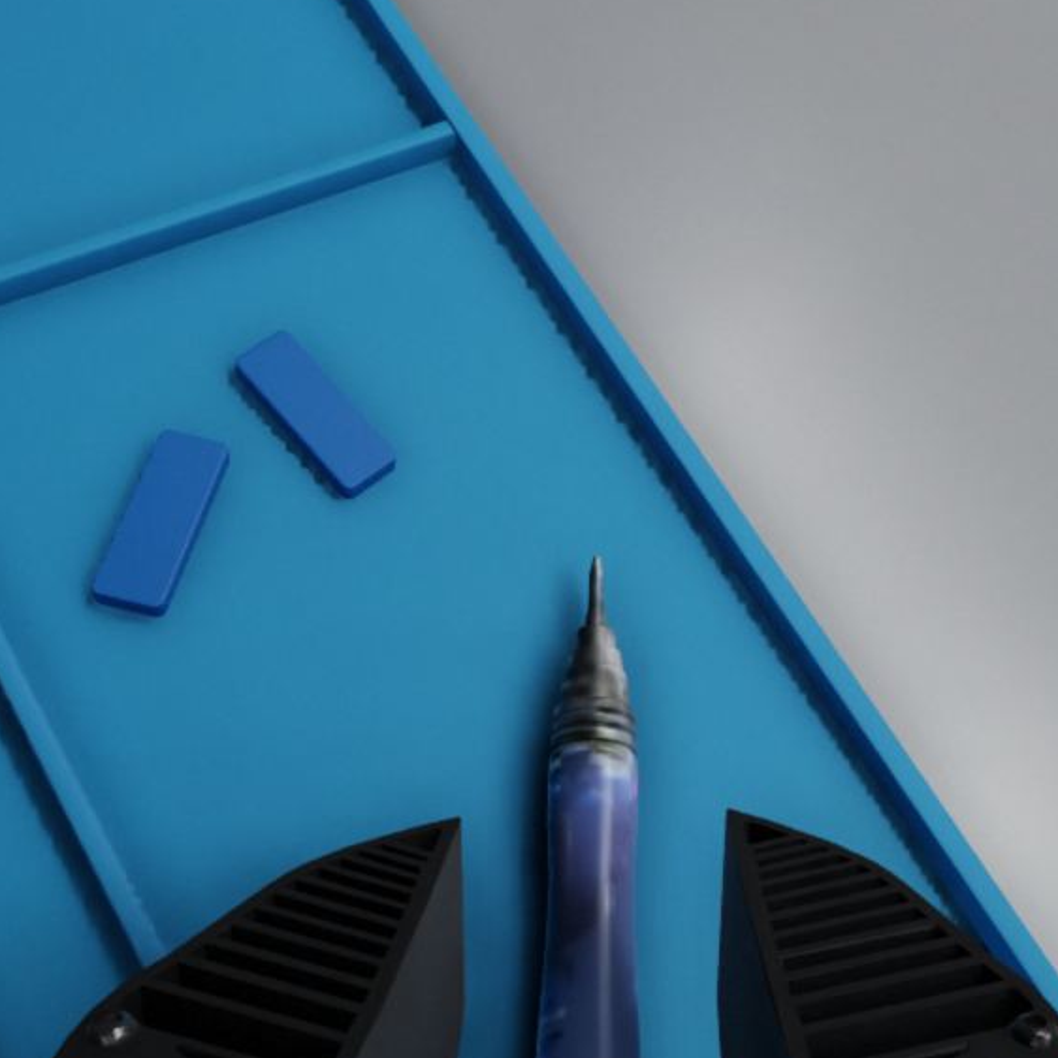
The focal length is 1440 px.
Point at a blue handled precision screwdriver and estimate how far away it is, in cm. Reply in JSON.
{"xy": [605, 1047], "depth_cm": 16.0}
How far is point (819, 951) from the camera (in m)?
0.126
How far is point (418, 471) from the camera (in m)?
0.199
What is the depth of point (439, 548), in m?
0.195
